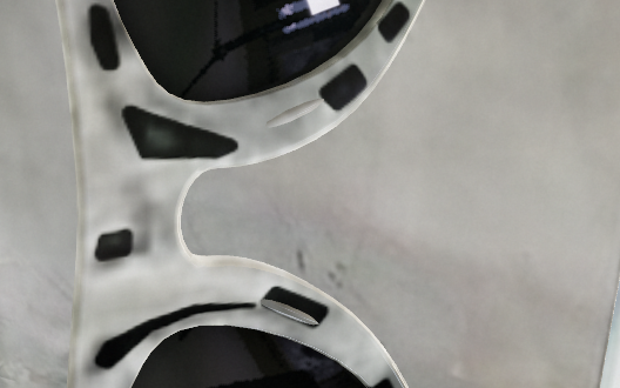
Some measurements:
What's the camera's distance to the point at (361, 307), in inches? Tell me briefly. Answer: The camera is 10.6 in from the point at (361, 307).
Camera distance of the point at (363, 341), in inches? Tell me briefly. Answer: Maybe 3.2 in.
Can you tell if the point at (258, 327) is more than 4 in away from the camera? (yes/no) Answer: no
